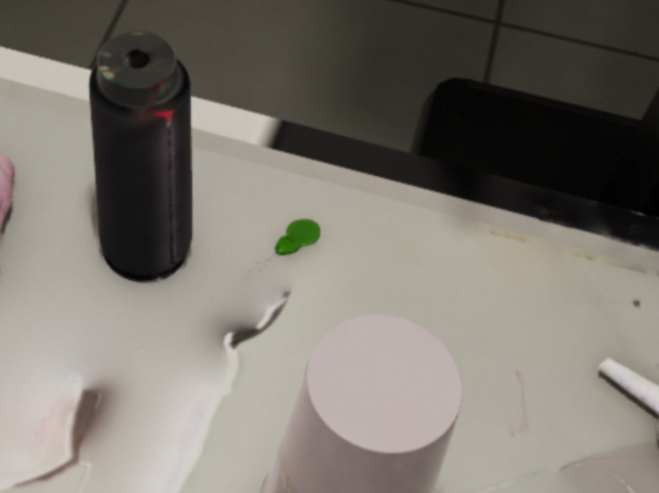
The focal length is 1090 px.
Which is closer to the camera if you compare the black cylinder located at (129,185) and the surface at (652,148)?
The black cylinder located at (129,185).
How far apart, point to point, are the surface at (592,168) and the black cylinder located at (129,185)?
37.0 inches.
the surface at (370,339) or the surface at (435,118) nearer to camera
The surface at (370,339).
